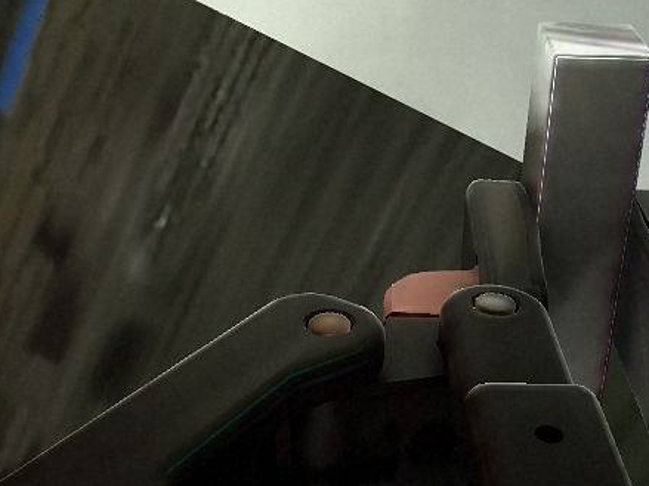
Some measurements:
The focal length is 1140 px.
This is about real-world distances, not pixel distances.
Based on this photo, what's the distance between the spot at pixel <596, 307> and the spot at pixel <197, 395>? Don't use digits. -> seven centimetres
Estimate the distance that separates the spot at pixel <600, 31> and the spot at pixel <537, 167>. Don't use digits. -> two centimetres
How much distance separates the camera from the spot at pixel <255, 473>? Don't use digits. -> twelve centimetres
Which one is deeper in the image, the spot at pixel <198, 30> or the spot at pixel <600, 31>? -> the spot at pixel <198, 30>
